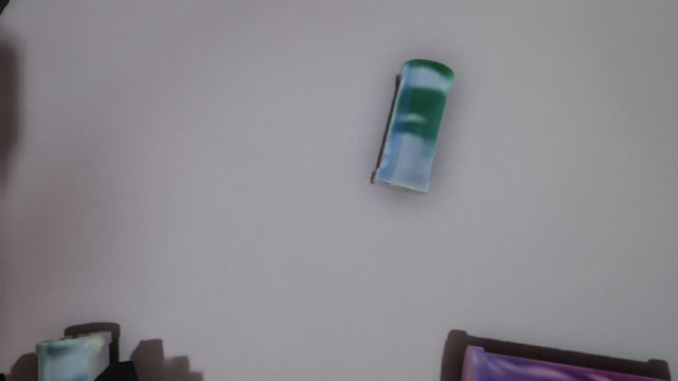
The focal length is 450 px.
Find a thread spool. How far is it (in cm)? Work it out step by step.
Position in the image: (406, 130)
Opposite edges: (399, 191), (429, 60)
Size in pixels = sqrt((429 - 399)**2 + (191 - 60)**2) = 134 px
True size ~ 3.6 cm
Distance from the camera = focal length * true size / size in pixels = 450 * 3.6 / 134 = 12.1 cm
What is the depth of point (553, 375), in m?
0.097
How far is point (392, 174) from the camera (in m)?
0.114
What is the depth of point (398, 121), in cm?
11.8
